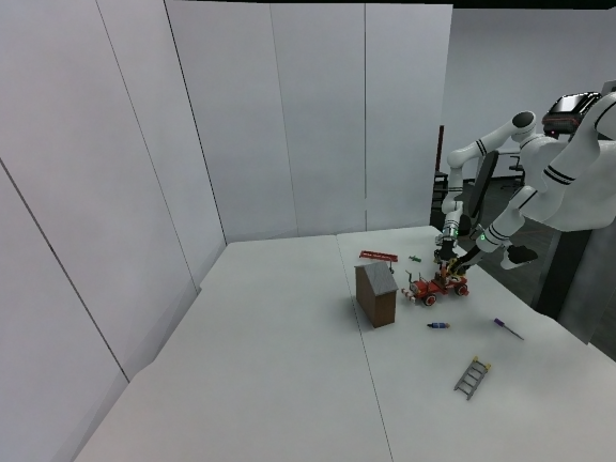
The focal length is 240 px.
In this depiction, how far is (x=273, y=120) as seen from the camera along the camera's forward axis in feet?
3.945

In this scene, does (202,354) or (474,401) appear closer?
(474,401)

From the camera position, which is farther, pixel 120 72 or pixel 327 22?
pixel 327 22

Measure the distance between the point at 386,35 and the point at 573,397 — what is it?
1.406 metres

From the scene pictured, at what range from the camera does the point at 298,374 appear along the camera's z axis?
2.020ft

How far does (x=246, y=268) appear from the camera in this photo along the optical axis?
1.139 metres

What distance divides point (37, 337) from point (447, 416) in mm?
793

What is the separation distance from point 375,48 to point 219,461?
4.840 ft

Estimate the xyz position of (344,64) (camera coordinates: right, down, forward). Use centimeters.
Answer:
(19.5, -77.0, 109.2)

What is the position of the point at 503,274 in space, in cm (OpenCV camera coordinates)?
(184.6, 40.3, 195.1)

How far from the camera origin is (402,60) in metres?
1.068

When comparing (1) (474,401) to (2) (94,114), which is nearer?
(1) (474,401)

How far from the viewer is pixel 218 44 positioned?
1.091m

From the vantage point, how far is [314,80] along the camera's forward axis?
1127 millimetres

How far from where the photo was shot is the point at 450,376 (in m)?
0.534

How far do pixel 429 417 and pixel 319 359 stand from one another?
0.938 feet

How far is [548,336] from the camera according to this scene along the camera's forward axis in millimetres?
576
